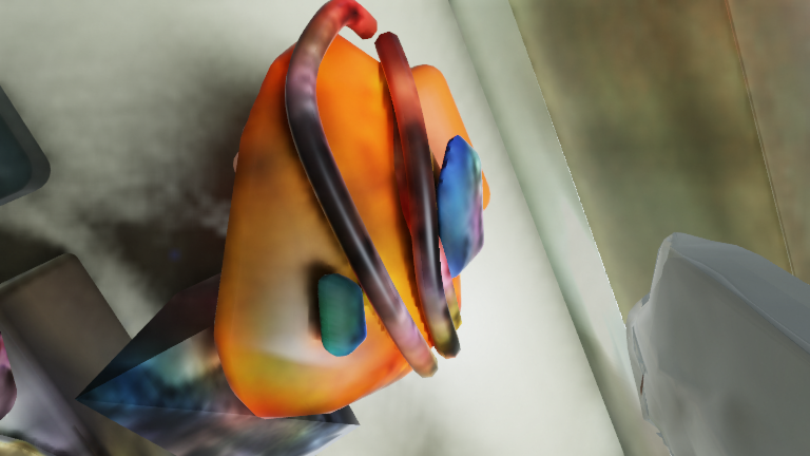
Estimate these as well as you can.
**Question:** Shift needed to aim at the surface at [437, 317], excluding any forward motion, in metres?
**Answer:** right: 0.017 metres; down: 0.026 metres

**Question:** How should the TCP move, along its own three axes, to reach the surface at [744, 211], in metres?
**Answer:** right: 0.125 metres; down: 0.015 metres; forward: 0.088 metres

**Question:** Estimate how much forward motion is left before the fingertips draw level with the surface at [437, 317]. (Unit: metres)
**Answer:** about 0.034 metres

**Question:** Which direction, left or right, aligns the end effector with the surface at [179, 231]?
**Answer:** left

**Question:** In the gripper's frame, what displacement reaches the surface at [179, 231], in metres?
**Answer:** left: 0.094 metres; down: 0.041 metres; forward: 0.141 metres

